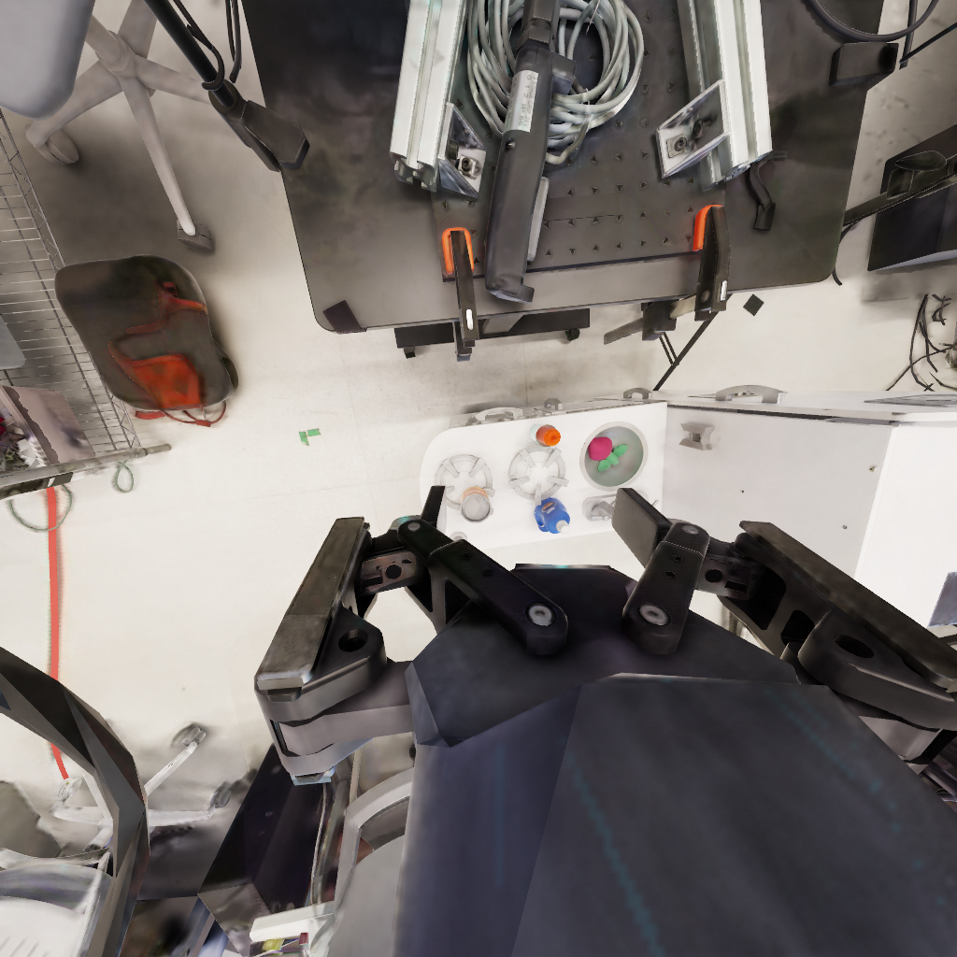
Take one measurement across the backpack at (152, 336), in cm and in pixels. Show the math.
True size ≈ 32.7 cm
Opposite edges: (98, 368), (206, 306)
Size in the image = sqrt((206 - 98)^2 + (368 - 306)^2) = 125 px
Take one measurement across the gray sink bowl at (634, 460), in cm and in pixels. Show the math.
True size ≈ 16.4 cm
Opposite edges: (613, 421), (613, 490)
Size in the image = 490 - 421 = 69 px
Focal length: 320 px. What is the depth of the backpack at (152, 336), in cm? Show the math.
Distance from the camera = focal length * true size / size in the image = 320 * 32.7 / 125 = 83.7 cm
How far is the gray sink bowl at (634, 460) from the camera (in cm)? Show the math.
Distance from the camera = focal length * true size / size in the image = 320 * 16.4 / 69 = 76.1 cm
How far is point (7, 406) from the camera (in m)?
0.728
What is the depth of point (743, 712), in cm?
3.6
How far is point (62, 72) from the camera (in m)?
0.481
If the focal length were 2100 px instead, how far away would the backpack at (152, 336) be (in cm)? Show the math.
Distance from the camera = focal length * true size / size in the image = 2100 * 32.7 / 125 = 549.4 cm
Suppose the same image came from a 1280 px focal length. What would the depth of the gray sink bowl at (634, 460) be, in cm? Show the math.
Distance from the camera = focal length * true size / size in the image = 1280 * 16.4 / 69 = 304.2 cm
